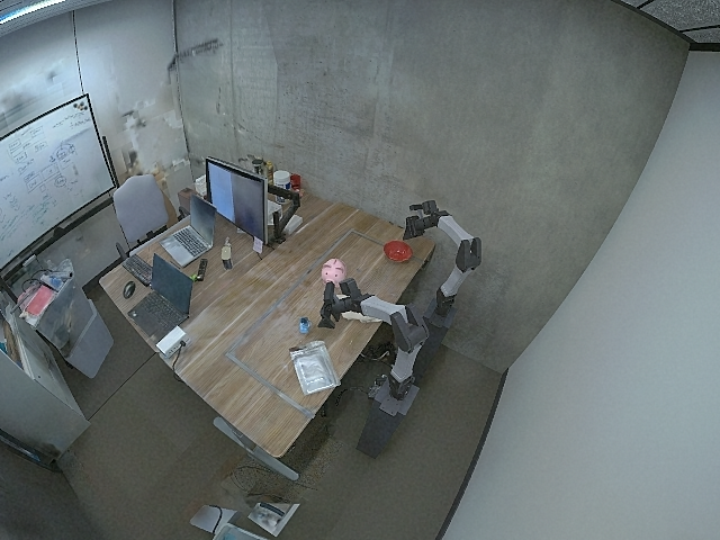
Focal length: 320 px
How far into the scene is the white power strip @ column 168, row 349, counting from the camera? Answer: 119 cm
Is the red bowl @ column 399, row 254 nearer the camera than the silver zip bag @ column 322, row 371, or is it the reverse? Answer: the silver zip bag
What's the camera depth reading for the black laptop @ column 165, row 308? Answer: 141 cm
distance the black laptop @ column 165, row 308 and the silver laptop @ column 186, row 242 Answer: 52 cm
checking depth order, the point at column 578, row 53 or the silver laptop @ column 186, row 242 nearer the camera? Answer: the point at column 578, row 53
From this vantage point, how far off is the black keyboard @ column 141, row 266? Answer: 158 cm
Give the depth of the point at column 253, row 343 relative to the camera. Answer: 132 cm
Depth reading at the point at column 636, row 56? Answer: 78 cm
